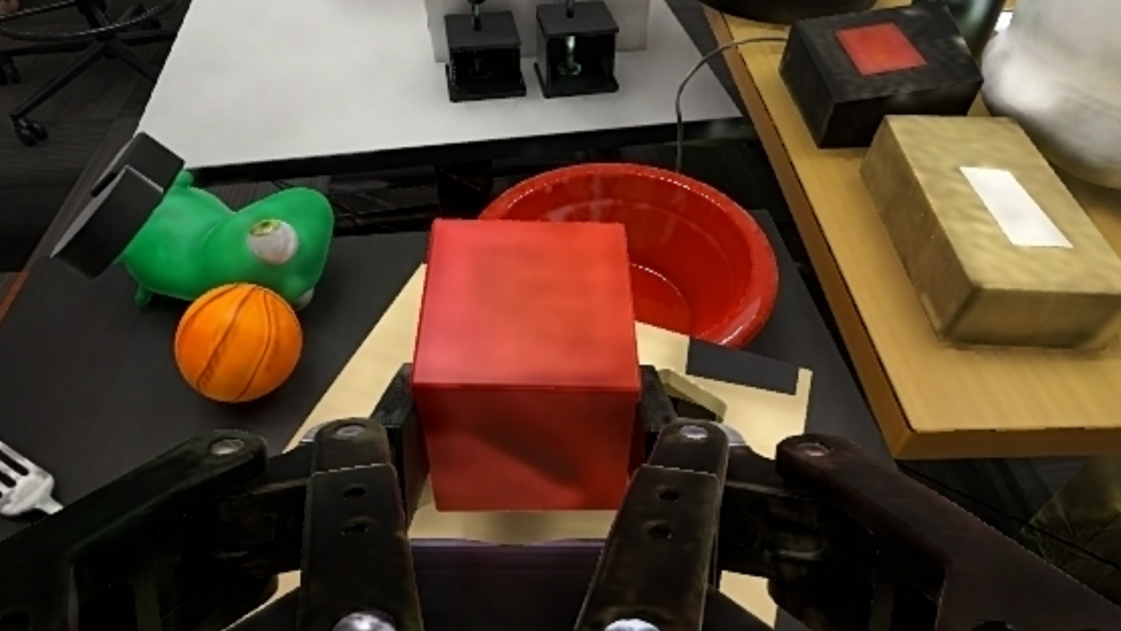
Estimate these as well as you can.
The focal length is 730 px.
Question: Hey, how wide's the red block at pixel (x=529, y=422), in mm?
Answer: 45 millimeters

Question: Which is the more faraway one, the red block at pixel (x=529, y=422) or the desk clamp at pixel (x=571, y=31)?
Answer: the desk clamp

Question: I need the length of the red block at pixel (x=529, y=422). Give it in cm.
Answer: 6.8 centimeters

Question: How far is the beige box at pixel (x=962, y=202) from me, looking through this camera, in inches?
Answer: 16.5 inches

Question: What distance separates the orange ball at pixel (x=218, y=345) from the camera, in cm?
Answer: 35.9 centimeters

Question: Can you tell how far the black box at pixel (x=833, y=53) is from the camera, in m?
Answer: 0.540 meters

